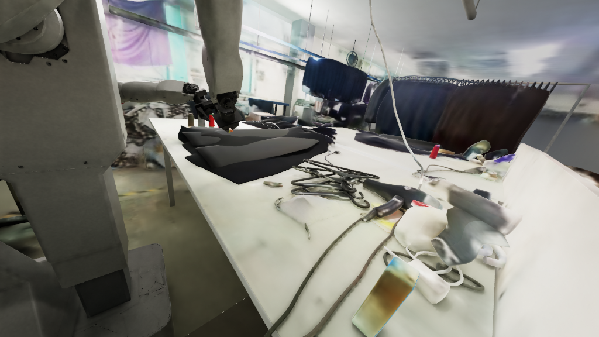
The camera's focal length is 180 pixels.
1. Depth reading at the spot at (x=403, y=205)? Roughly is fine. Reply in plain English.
Seen from the camera, the spot at (x=403, y=205) lies at a depth of 26 inches.
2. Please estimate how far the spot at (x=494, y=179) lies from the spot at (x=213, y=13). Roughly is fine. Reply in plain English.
The spot at (x=213, y=13) lies at a distance from the spot at (x=494, y=179) of about 70 inches.
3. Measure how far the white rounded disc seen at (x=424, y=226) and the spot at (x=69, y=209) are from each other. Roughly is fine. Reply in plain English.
The real-world distance between the white rounded disc seen at (x=424, y=226) and the spot at (x=69, y=209) is approximately 39 inches.
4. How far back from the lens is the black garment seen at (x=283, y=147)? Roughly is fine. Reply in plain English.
The distance between the lens and the black garment seen at (x=283, y=147) is 41 inches.
